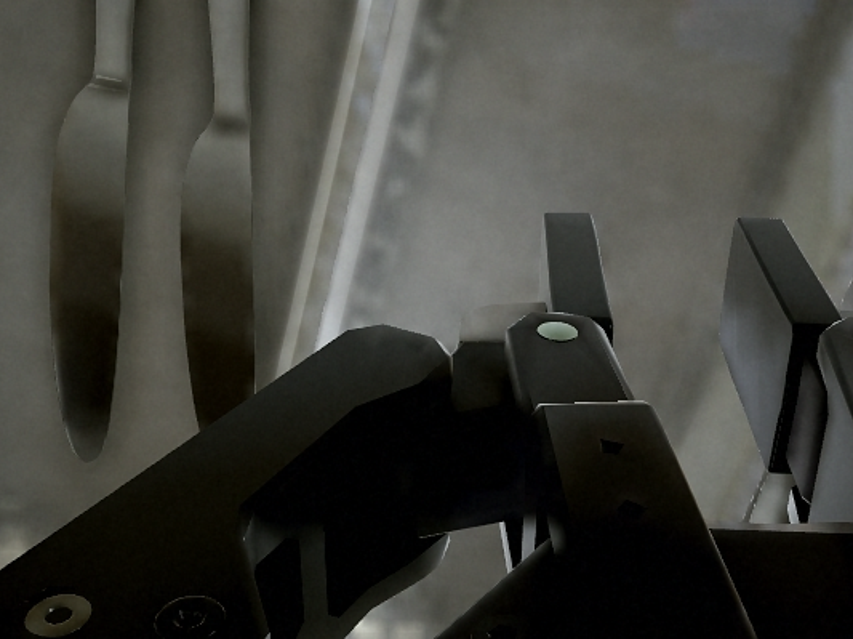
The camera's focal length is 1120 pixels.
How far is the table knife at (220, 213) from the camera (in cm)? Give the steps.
Actual size ≈ 2.0 cm
Edges: (181, 215), (252, 213)
Apparent size = √((252 − 181)² + (215 − 213)²) = 71 px
Distance from the camera = focal length × actual size / apparent size = 1120 × 2.0 / 71 = 31.5 cm
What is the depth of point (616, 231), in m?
0.306
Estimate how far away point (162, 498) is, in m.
0.097
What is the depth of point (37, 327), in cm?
32.3
